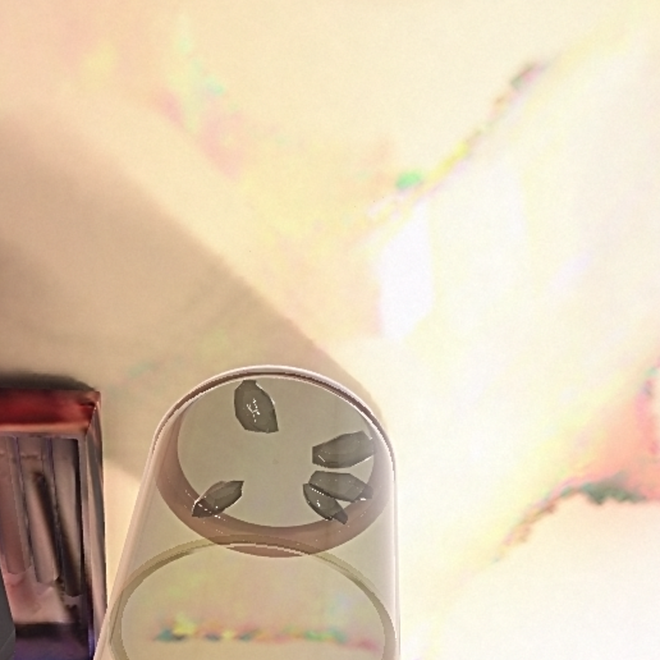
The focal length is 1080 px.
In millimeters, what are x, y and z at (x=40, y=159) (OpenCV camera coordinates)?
(-73, -43, 280)

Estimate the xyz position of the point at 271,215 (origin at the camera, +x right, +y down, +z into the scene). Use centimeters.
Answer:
(-1.5, -3.0, 28.6)

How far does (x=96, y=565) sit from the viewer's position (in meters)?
0.340

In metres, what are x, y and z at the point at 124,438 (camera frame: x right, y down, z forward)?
(-0.062, 0.033, 0.329)

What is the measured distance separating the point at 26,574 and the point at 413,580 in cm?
12.9

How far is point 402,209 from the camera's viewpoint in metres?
0.283

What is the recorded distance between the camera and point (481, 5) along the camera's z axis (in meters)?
0.254

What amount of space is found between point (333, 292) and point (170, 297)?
45mm

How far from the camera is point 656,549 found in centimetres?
34.6

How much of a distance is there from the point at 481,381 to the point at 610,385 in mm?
38

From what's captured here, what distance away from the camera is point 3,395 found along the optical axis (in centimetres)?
31.6

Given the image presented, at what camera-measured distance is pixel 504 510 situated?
13.36 inches

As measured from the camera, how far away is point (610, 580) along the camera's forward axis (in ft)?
1.164

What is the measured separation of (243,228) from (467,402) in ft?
0.277

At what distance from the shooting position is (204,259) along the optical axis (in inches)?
11.56

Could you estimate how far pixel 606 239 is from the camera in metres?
0.286
